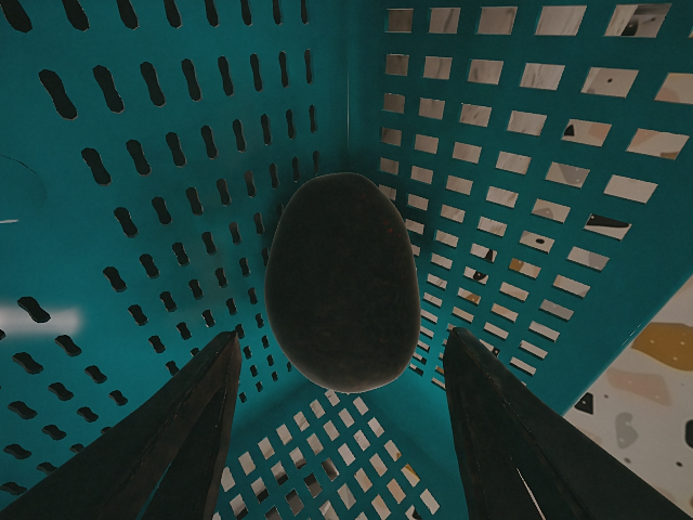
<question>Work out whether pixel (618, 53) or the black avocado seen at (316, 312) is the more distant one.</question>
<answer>black avocado seen at (316, 312)</answer>
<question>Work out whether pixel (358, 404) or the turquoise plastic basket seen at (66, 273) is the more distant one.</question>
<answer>pixel (358, 404)</answer>
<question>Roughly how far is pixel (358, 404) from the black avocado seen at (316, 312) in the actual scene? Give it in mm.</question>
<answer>204</answer>
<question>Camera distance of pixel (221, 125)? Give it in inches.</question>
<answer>3.4</answer>
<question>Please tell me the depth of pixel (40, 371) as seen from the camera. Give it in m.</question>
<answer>0.087</answer>
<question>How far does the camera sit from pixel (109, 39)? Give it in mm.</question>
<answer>64</answer>
